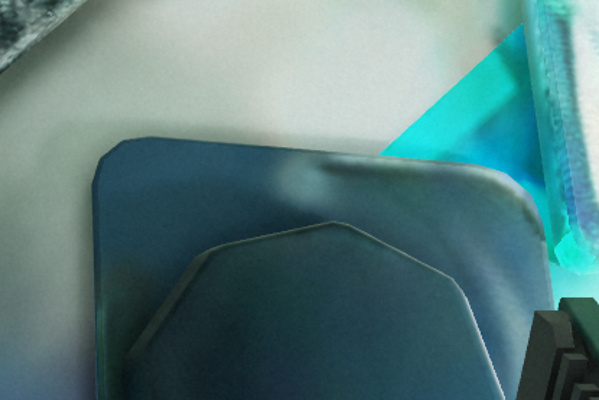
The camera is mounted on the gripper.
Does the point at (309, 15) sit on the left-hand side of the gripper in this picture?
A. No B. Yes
A
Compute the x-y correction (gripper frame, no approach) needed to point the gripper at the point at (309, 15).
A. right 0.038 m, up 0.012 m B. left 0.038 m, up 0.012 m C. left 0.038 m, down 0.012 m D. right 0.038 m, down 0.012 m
D
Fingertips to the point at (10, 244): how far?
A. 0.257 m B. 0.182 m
B
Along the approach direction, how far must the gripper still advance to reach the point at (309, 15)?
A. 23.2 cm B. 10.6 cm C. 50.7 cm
A
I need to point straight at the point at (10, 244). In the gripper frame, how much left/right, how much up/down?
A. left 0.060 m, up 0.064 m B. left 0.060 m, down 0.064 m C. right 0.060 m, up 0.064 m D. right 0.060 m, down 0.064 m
B
